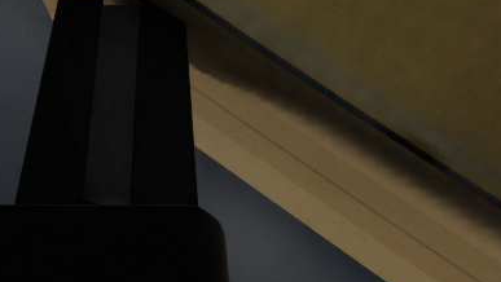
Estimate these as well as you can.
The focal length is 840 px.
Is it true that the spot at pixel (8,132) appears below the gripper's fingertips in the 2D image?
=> yes
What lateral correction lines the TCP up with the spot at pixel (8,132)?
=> 4.0 cm to the left
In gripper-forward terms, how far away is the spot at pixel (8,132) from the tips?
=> 5.9 cm
